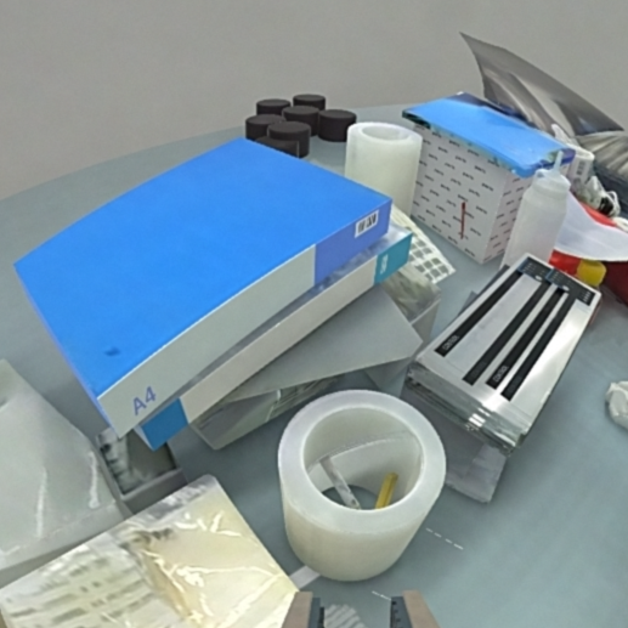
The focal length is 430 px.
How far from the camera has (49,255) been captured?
0.966ft

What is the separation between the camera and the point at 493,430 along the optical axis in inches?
11.84

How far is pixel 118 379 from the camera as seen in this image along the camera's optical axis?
0.208 metres

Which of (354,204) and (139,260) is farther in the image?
(354,204)

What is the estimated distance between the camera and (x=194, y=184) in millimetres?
388

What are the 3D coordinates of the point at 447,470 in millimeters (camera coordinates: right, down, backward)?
(127, 150, -379)

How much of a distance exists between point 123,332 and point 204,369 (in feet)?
0.193

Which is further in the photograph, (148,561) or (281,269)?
(281,269)

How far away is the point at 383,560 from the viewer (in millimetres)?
276

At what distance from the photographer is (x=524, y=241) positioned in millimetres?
500

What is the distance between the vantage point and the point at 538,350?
1.123 ft

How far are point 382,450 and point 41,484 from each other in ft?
0.909

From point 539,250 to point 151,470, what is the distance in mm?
501

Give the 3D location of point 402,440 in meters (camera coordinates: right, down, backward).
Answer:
(0.063, 0.091, -0.295)

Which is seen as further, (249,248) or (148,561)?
(249,248)

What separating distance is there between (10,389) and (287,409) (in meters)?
0.284

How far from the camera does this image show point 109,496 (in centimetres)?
28.0
